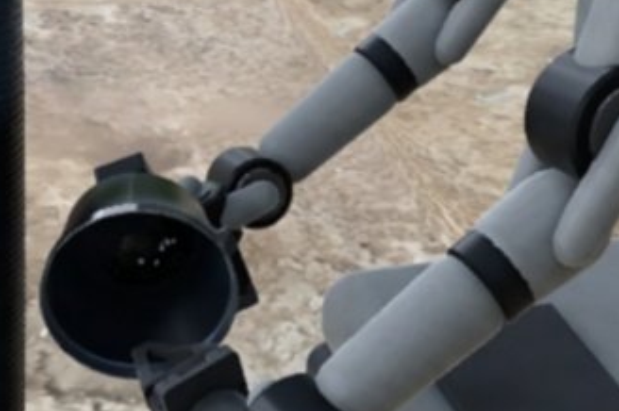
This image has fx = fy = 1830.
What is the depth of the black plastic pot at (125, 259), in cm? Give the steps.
Physical size ≈ 14.6 cm
Edge pixels: (41, 312), (218, 238)
Apparent size = sqrt((218 - 41)^2 + (312 - 238)^2) = 192 px
Depth = focal length * physical size / apparent size = 1830 * 14.6 / 192 = 139.2 cm
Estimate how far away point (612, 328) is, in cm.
165.0
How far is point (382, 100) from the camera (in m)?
1.598
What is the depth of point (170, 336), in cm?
140.7
